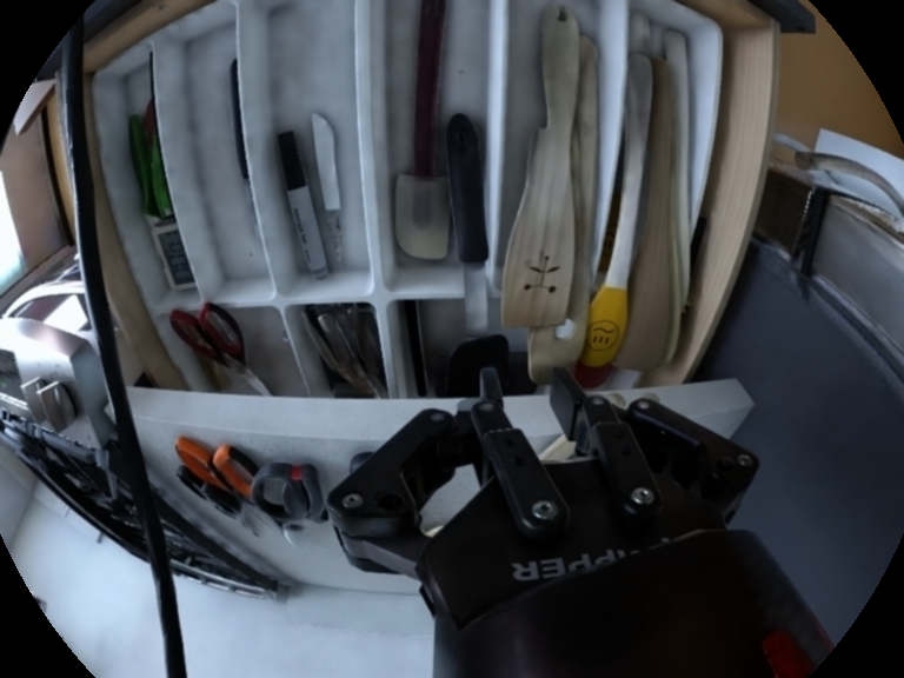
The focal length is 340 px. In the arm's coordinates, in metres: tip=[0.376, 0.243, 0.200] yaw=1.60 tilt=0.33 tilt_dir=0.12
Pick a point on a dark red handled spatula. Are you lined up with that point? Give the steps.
Dark red handled spatula: at (425, 239)
Where the gripper would land: (490, 271)
Gap right in the image ≈ -0.054 m
Gap up in the image ≈ 0.019 m
Image right, in the arm's axes = (cos(yaw), sin(yaw)) = (cos(1.60), sin(1.60)) = (-0.029, 1.000)
Image up, in the arm's axes = (-sin(yaw), cos(yaw)) = (-1.000, -0.029)
Move = gap right * image right + gap up * image up = -0.054 * (-0.029, 1.000) + 0.019 * (-1.000, -0.029) = (-0.017, -0.055) m
Target = tip + move = (0.376, 0.243) + (-0.017, -0.055) = (0.359, 0.188) m
Length of the move = sqrt((-0.017)^2 + (-0.055)^2) = 0.058 m
Lined up (within 0.02 m)? 0.058 >= 0.02, so no
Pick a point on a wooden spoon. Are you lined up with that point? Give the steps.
Wooden spoon: at (563, 351)
Where the gripper would land: (490, 271)
Gap right in the image ≈ 0.068 m
Gap up in the image ≈ -0.074 m
Image right, in the arm's axes = (cos(yaw), sin(yaw)) = (cos(1.60), sin(1.60)) = (-0.029, 1.000)
Image up, in the arm's axes = (-sin(yaw), cos(yaw)) = (-1.000, -0.029)
Move = gap right * image right + gap up * image up = 0.068 * (-0.029, 1.000) + (-0.074) * (-1.000, -0.029) = (0.072, 0.070) m
Target = tip + move = (0.376, 0.243) + (0.072, 0.070) = (0.448, 0.313) m
Length of the move = sqrt(0.072^2 + 0.070^2) = 0.100 m
Lined up (within 0.02 m)? 0.100 >= 0.02, so no
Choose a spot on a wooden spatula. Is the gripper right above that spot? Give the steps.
Wooden spatula: at (532, 296)
Where the gripper would land: (490, 271)
Gap right in the image ≈ 0.033 m
Gap up in the image ≈ -0.018 m
Image right, in the arm's axes = (cos(yaw), sin(yaw)) = (cos(1.60), sin(1.60)) = (-0.029, 1.000)
Image up, in the arm's axes = (-sin(yaw), cos(yaw)) = (-1.000, -0.029)
Move = gap right * image right + gap up * image up = 0.033 * (-0.029, 1.000) + (-0.018) * (-1.000, -0.029) = (0.017, 0.034) m
Target = tip + move = (0.376, 0.243) + (0.017, 0.034) = (0.393, 0.277) m
Length of the move = sqrt(0.017^2 + 0.034^2) = 0.038 m
Lined up (within 0.02 m)? 0.038 >= 0.02, so no
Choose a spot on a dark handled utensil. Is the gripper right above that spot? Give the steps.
Dark handled utensil: at (467, 185)
Where the gripper would land: (490, 271)
Gap right in the image ≈ -0.018 m
Gap up in the image ≈ 0.070 m
Image right, in the arm's axes = (cos(yaw), sin(yaw)) = (cos(1.60), sin(1.60)) = (-0.029, 1.000)
Image up, in the arm's axes = (-sin(yaw), cos(yaw)) = (-1.000, -0.029)
Move = gap right * image right + gap up * image up = -0.018 * (-0.029, 1.000) + 0.070 * (-1.000, -0.029) = (-0.069, -0.020) m
Target = tip + move = (0.376, 0.243) + (-0.069, -0.020) = (0.307, 0.223) m
Length of the move = sqrt((-0.069)^2 + (-0.020)^2) = 0.072 m
Lined up (within 0.02 m)? 0.072 >= 0.02, so no
